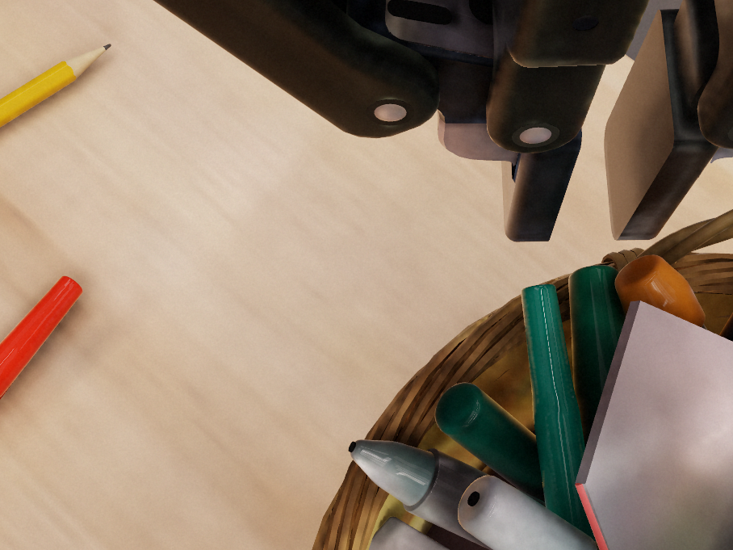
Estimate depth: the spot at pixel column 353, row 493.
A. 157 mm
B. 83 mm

A.

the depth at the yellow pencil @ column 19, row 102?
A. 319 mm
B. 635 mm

A.

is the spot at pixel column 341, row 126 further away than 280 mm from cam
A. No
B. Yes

A.

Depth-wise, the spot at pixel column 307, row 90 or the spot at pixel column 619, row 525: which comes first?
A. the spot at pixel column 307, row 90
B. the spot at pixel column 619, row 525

A.

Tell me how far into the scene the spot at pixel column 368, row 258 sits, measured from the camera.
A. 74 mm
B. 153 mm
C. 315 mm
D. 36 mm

C.

